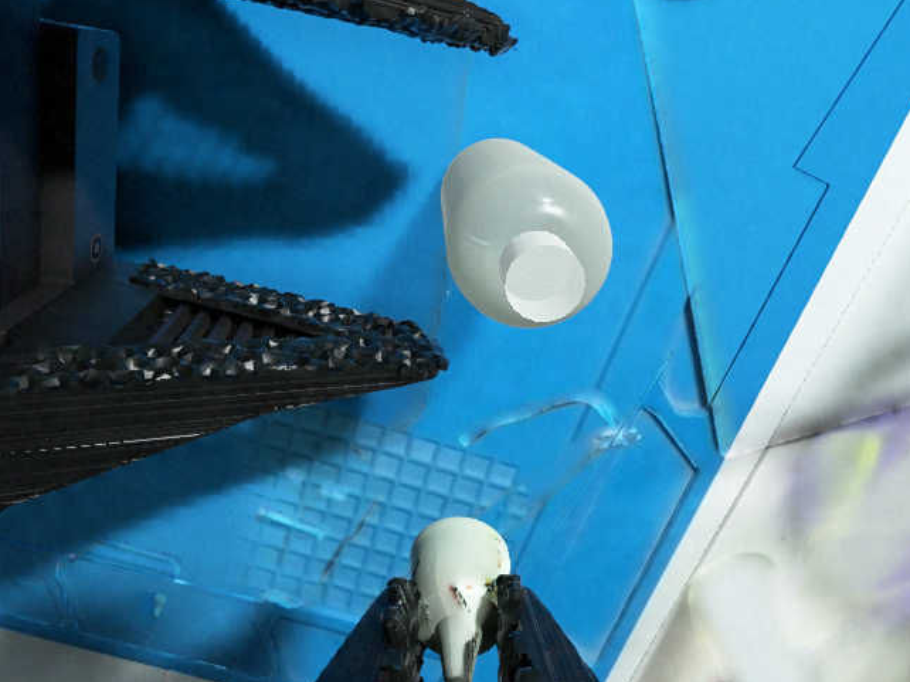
Input: Looking at this photo, what's the depth of the small white bottle seen at (x=513, y=274) in centimeters? Number only.
Output: 9.0
Input: Up or down, going by the wrist camera, to point the end effector at the small white bottle seen at (x=513, y=274)?
Output: up
Input: Which way is the small white bottle seen at (x=513, y=274) from the fingertips, left or right, and how far in centimeters? Number only. Use signs: + is right.
Output: 0.7
